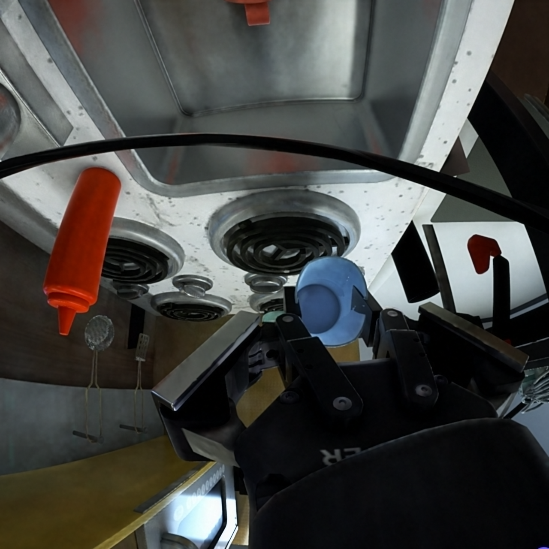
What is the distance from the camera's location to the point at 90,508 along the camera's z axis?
0.127 m

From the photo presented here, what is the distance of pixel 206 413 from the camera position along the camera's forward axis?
7.4 cm

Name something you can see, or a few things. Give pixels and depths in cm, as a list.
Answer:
- stove knob (125, 291): 34.8 cm
- light blue cup (333, 299): 20.8 cm
- hanging utensil (101, 331): 27.9 cm
- coiled grey cable (536, 391): 22.1 cm
- red squeeze bottle (87, 224): 13.6 cm

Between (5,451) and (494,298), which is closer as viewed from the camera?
(5,451)

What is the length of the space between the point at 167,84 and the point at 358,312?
20.0 cm

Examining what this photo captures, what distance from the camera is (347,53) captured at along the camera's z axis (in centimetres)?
14.6

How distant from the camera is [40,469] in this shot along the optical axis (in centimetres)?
16.3

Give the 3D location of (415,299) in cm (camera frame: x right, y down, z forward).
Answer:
(45.3, 8.0, 83.1)

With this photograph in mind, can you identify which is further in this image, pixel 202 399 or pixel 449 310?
pixel 449 310

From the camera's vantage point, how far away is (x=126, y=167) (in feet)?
0.513

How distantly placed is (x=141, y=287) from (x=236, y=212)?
226mm

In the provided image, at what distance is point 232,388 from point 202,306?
1.071ft

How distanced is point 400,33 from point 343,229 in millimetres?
157

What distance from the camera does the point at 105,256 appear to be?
0.232 metres

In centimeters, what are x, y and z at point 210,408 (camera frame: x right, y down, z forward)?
(-1.9, 4.0, 7.6)

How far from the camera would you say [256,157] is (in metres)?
0.177

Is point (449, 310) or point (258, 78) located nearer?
point (258, 78)

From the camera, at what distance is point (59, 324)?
12.3 centimetres
